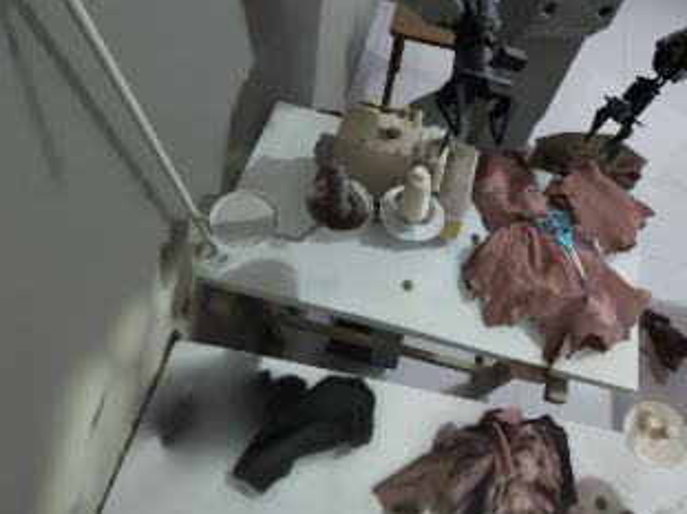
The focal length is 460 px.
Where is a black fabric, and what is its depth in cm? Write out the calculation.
Pixel: (343, 413)
Endpoints: (236, 464), (375, 397)
Span in the image = √((375 - 236)² + (464 - 397)²) = 154 px
Real span ≈ 26.7 cm
Depth = focal length × real span / span in the image = 460 × 26.7 / 154 = 79.8 cm
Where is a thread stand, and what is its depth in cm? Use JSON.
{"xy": [259, 217], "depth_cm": 79.2}
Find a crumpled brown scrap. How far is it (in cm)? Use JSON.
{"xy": [659, 332], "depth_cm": 178.9}
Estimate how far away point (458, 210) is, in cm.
95.4
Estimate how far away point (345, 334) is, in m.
1.404
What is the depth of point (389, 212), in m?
0.811
